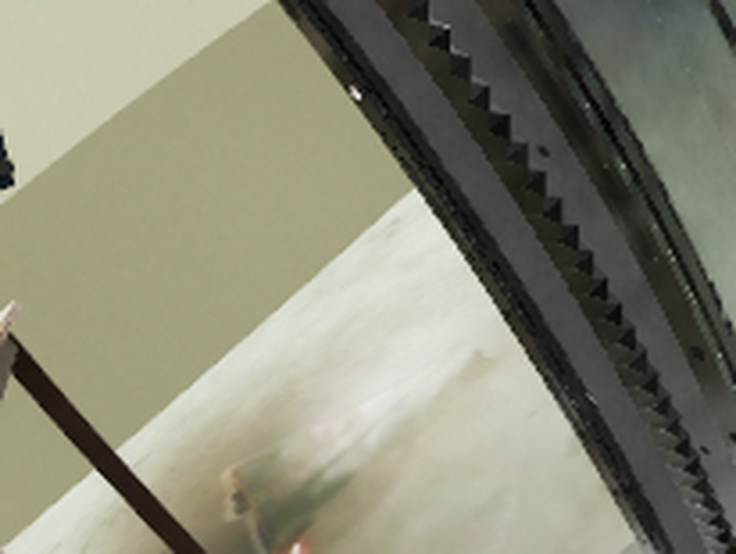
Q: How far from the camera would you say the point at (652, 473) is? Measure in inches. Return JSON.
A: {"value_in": 15.1}
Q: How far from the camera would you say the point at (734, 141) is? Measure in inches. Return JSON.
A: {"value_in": 10.7}
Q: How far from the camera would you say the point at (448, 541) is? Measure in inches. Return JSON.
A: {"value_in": 58.0}
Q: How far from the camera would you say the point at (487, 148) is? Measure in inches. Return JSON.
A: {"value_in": 11.0}
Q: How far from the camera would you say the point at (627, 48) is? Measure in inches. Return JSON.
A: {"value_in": 8.4}
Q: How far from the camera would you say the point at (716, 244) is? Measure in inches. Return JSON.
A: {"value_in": 9.1}
